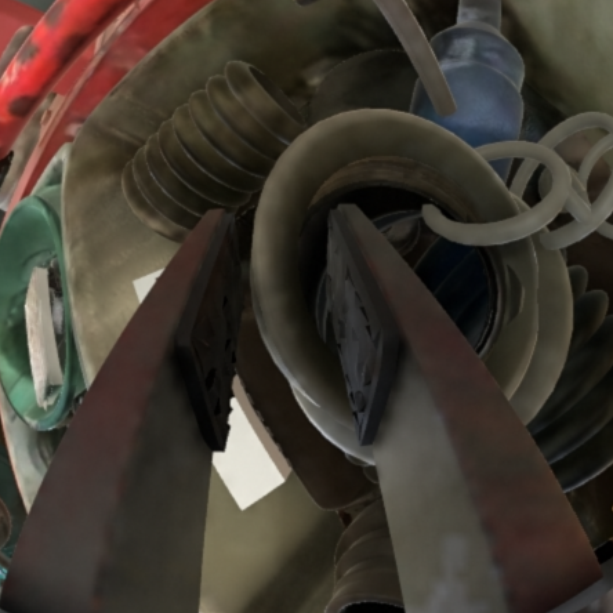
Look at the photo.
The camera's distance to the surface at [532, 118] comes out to 18 cm.
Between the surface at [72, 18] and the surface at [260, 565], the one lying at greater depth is the surface at [260, 565].
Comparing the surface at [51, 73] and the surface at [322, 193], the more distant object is the surface at [51, 73].
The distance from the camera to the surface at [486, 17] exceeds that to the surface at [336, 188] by 4 cm.
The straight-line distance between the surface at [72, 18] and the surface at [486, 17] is 24 cm.
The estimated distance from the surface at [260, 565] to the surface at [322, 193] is 21 cm.
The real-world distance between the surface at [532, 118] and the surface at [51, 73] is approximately 31 cm.
